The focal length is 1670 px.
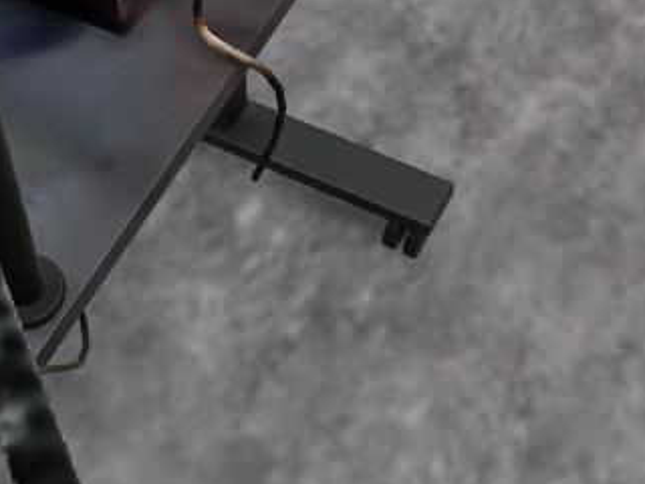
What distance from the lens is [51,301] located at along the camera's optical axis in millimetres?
1001

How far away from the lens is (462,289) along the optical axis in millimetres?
1982

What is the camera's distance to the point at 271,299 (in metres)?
1.969

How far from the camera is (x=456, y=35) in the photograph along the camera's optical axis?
221.0 centimetres

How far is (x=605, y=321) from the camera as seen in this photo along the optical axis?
196.0cm

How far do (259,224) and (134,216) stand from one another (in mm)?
981

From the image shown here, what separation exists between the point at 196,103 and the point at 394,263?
925mm

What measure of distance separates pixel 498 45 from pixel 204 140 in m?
0.434

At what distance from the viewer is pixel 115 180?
106.4 cm

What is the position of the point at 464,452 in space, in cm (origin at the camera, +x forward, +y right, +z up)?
(185.8, 15.8, -23.4)

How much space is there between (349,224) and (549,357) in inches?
11.53

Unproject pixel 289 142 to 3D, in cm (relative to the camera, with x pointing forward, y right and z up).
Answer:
(200.0, -4.0, 11.9)

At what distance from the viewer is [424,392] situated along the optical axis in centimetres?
190.1

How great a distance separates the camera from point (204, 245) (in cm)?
201.2

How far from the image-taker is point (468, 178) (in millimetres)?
2076

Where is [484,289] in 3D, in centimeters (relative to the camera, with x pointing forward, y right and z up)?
(198.3, 19.1, -5.6)
